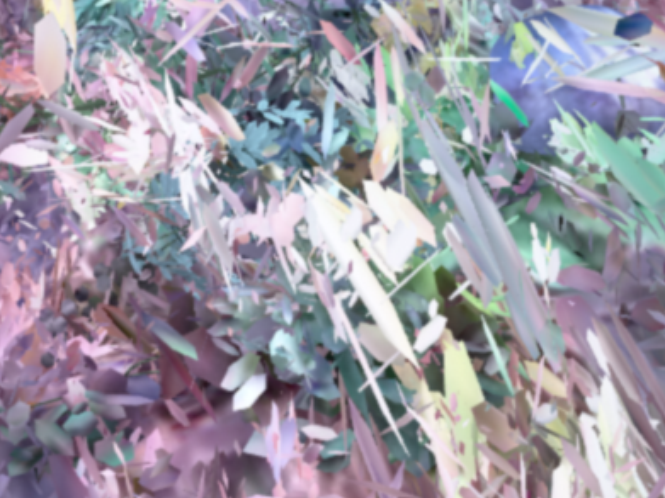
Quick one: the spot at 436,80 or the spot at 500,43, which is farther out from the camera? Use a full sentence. Of the two, the spot at 500,43 and the spot at 436,80, the farther is the spot at 500,43.
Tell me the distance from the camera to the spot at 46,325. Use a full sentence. The camera sees the spot at 46,325 at a depth of 300 mm.
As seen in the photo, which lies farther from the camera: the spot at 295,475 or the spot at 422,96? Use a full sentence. For the spot at 295,475 versus the spot at 422,96, the deeper object is the spot at 295,475.
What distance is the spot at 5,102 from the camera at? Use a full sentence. The spot at 5,102 has a depth from the camera of 376 mm.
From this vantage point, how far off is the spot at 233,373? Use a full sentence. The distance from the camera to the spot at 233,373 is 276 mm.
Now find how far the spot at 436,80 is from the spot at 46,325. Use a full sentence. distance from the spot at 46,325 to the spot at 436,80 is roughly 165 mm
